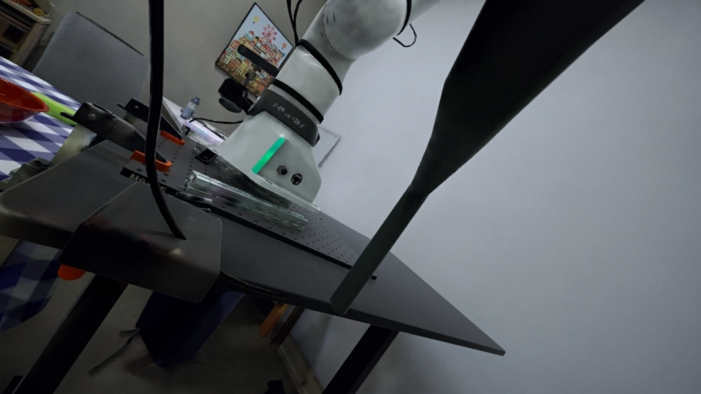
Is point (x=309, y=263) or point (x=415, y=167) the nearer one?
1. point (x=415, y=167) 2. point (x=309, y=263)

2

Please determine how far apart point (x=630, y=102) and point (x=415, y=167) are.
1. 34.8 in 2. 176.1 in 3. 102.6 in 4. 59.7 in

1

Need the closer of point (x=630, y=102) and point (x=65, y=330) to the camera.
1. point (x=65, y=330) 2. point (x=630, y=102)

1

How far is point (x=528, y=297) from where the picture was taken?
1. 37.5 in 2. 17.5 in

1

the camera and point (x=255, y=205) less than 7.9 in apart?
1. No 2. Yes

1

How far back from the lens is point (x=10, y=135)?
1. 38.1 in 2. 17.9 in 3. 81.2 in 4. 8.4 in

2

